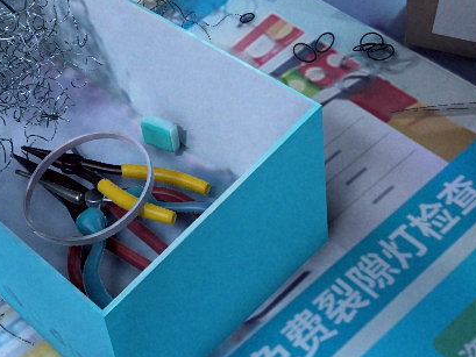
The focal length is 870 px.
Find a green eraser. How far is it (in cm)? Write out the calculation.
Location: (162, 133)
Edge pixels: (140, 126), (179, 139)
Apparent size = √((179 - 140)² + (139 - 126)²) = 41 px
True size ≈ 2.7 cm
Depth = focal length × true size / apparent size = 870 × 2.7 / 41 = 57.3 cm
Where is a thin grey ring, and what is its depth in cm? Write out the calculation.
Location: (143, 201)
Edge pixels: (40, 237), (137, 140)
Apparent size = √((137 - 40)² + (237 - 140)²) = 137 px
True size ≈ 8.5 cm
Depth = focal length × true size / apparent size = 870 × 8.5 / 137 = 54.0 cm
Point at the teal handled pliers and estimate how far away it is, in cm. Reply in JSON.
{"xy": [87, 222], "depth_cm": 52.6}
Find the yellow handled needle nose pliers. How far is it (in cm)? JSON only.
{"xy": [107, 187], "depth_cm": 54.0}
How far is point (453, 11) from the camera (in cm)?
59.9
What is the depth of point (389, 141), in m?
0.577
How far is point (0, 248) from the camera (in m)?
0.458
